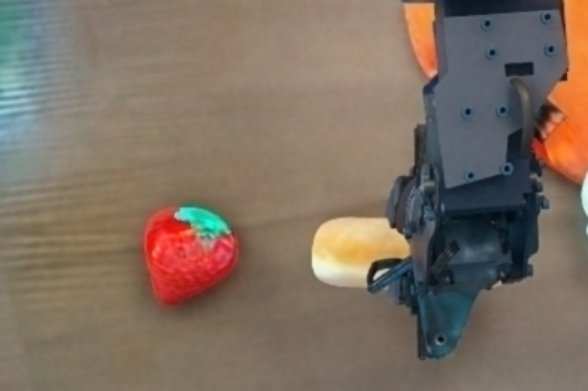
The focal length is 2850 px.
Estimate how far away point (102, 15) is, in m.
1.305
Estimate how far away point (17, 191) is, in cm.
129.1
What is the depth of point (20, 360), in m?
1.280
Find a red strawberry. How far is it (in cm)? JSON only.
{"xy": [185, 244], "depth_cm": 125.2}
